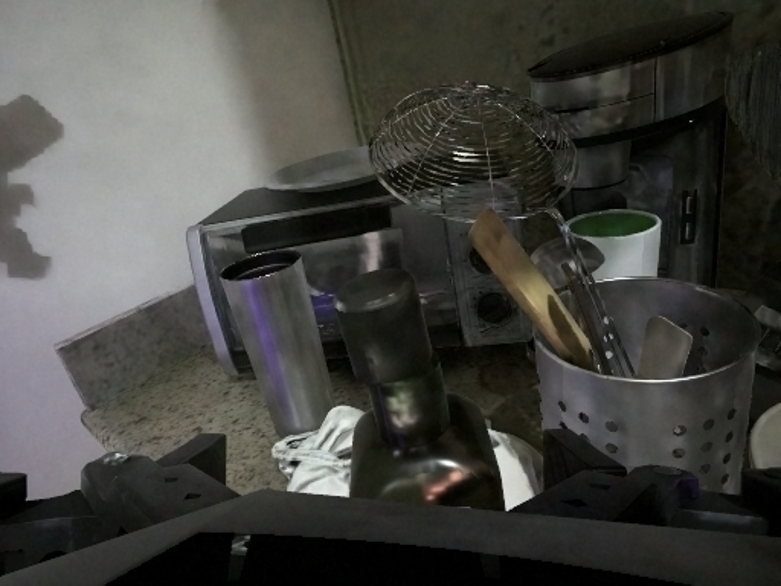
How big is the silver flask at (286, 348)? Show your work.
True span: about 19.3 cm
Opposite edges: (256, 255), (314, 430)
Span in the image = sqrt((314 - 256)^2 + (430 - 255)^2) = 184 px
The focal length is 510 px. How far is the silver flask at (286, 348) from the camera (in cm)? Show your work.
Depth = focal length * true span / span in the image = 510 * 19.3 / 184 = 53.5 cm
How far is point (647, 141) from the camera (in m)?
0.48
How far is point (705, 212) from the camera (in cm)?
49.2
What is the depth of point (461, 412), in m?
0.20
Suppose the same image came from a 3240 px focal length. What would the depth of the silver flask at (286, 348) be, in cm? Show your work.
Depth = focal length * true span / span in the image = 3240 * 19.3 / 184 = 339.8 cm
